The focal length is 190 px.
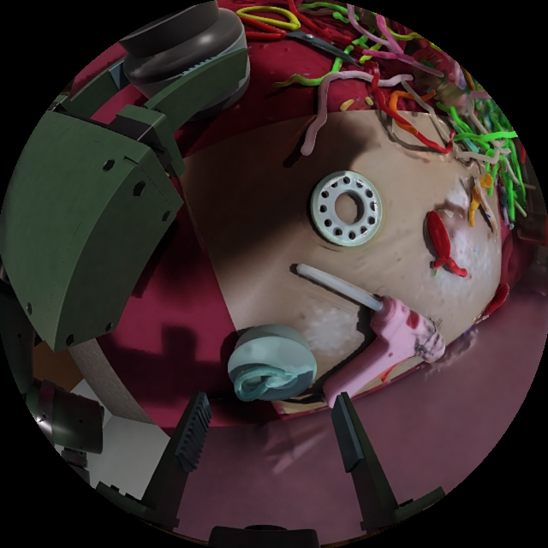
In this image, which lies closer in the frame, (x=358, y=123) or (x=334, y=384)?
(x=358, y=123)

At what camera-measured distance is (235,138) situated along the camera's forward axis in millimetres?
112

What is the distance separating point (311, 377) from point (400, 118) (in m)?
0.211

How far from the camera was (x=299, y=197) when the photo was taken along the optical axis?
12.3 centimetres

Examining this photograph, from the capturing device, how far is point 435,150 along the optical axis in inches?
4.27

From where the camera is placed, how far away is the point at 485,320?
5.91 inches

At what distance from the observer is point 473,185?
11.3 centimetres

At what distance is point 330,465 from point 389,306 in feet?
0.497

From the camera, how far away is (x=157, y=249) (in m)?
0.133

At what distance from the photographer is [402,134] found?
0.353ft

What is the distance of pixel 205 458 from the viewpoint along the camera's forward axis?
0.442ft

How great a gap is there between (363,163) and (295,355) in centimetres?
14.6

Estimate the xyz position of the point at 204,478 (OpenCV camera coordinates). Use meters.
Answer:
(-0.072, 0.210, 0.108)

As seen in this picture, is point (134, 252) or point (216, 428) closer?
point (134, 252)

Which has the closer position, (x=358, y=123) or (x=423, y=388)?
(x=358, y=123)

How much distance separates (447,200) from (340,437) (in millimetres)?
208

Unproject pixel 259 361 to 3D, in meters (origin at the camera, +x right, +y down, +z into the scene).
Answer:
(-0.010, 0.060, 0.123)
